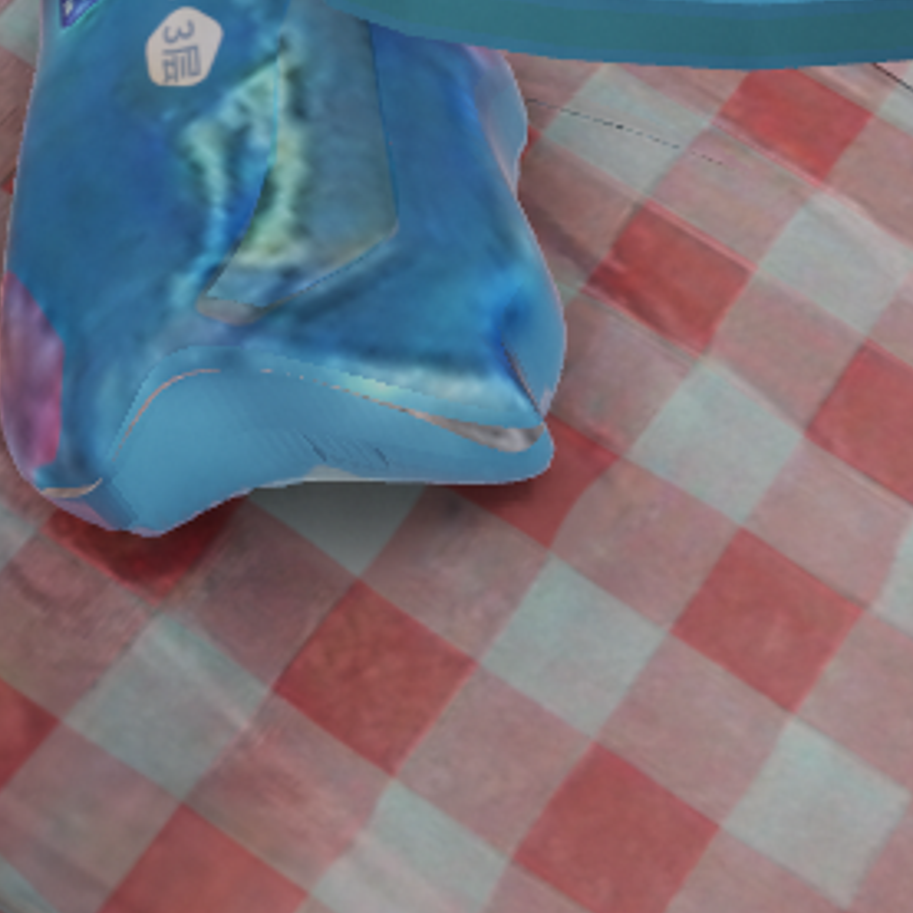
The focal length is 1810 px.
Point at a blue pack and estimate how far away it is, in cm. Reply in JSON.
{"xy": [173, 311], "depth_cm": 35.2}
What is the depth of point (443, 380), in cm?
36.4
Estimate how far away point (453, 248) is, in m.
0.372
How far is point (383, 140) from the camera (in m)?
0.376
